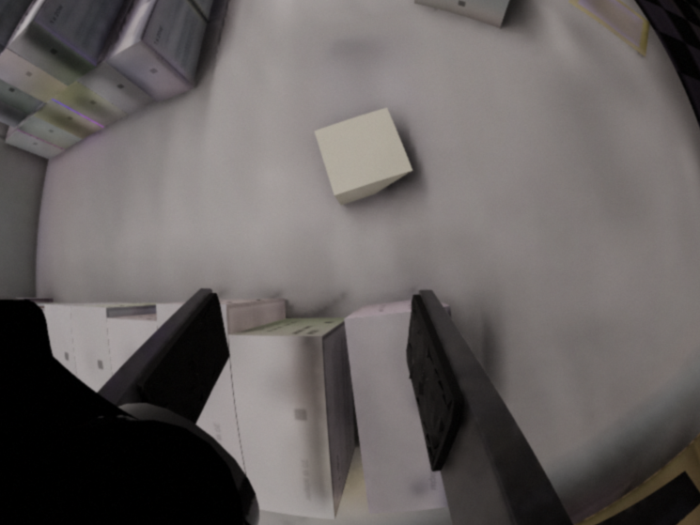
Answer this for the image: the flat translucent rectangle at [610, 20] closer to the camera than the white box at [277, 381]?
nope

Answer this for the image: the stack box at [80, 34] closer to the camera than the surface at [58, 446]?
nope

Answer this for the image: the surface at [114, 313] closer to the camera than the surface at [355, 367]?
nope

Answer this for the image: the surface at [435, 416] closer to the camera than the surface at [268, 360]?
yep

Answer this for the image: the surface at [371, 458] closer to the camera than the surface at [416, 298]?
nope

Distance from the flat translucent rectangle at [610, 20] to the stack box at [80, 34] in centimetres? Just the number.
52.1

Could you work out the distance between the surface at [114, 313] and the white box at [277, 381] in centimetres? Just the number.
11.5

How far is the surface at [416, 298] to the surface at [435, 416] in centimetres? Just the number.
3.6

